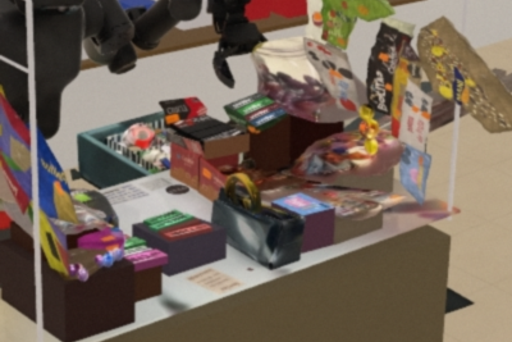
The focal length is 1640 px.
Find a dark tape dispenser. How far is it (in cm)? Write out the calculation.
Location: (279, 238)
Endpoints: (240, 250), (272, 206)
Size in the image = sqrt((272 - 240)^2 + (250 - 206)^2) = 54 px
Physical size: about 10.7 cm
Distance from the camera = focal length * physical size / size in the image = 1640 * 10.7 / 54 = 325.0 cm
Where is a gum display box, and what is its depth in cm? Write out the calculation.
Location: (259, 119)
Endpoints: (249, 96), (283, 166)
Size in the image = sqrt((283 - 249)^2 + (166 - 96)^2) = 78 px
Physical size: about 16.3 cm
Distance from the camera = focal length * physical size / size in the image = 1640 * 16.3 / 78 = 342.7 cm
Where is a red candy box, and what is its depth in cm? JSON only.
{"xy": [179, 156], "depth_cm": 344.1}
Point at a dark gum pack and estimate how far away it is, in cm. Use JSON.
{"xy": [222, 130], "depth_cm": 343.6}
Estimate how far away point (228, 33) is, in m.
3.72
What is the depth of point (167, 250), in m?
3.08
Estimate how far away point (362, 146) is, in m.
3.40
